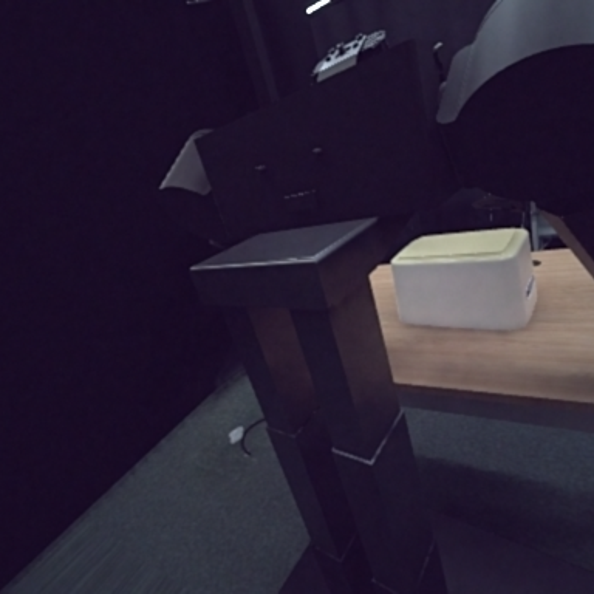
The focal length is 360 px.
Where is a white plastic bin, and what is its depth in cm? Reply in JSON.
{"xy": [491, 285], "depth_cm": 65.8}
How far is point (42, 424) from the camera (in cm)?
133.5
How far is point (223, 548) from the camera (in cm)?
116.7
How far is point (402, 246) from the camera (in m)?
2.20
